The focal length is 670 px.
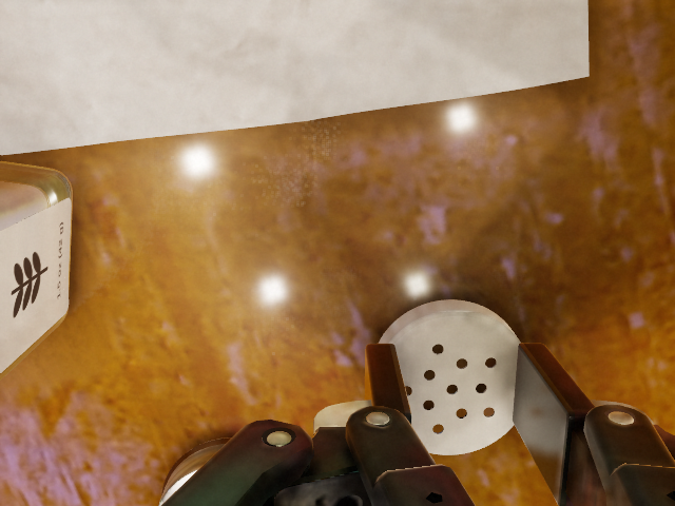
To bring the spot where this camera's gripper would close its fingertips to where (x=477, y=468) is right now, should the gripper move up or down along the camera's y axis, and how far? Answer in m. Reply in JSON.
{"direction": "down", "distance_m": 0.032}

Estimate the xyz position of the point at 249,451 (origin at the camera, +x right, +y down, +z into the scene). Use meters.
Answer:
(-0.015, 0.034, 0.113)

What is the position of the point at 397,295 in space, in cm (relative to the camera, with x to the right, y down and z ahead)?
(1.6, 1.2, 18.1)

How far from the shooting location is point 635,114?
169 mm

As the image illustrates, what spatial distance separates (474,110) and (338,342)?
0.235ft

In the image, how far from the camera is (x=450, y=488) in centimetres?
9.7

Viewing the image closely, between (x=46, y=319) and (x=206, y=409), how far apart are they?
0.05 m

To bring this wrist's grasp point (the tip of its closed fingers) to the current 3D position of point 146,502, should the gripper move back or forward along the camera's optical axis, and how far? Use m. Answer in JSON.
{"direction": "forward", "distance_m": 0.027}

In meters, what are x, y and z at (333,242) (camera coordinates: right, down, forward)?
(-0.001, -0.003, 0.177)

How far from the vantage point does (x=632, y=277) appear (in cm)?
18.0

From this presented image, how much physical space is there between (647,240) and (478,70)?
0.07 meters

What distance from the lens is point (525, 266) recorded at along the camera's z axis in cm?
17.9

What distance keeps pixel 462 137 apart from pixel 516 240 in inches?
1.24

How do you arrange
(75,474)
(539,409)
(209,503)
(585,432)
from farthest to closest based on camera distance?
1. (75,474)
2. (539,409)
3. (585,432)
4. (209,503)

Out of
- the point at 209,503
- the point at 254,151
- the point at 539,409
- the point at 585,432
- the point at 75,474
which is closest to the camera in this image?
the point at 209,503

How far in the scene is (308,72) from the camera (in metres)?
0.16

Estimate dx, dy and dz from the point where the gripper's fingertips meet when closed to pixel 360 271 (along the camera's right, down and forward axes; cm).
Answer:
(-2.3, -2.7, 0.8)

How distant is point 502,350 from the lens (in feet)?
0.54

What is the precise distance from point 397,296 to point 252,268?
4.0 centimetres

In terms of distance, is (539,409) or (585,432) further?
(539,409)

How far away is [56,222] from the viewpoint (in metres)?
0.16

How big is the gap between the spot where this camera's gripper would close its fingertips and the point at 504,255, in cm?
3.5

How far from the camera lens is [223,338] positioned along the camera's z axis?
0.18 meters

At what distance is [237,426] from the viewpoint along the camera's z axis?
0.19 meters

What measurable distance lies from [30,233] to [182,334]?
52 millimetres

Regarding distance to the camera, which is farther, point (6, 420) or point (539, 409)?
point (6, 420)

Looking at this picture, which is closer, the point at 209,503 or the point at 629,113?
the point at 209,503
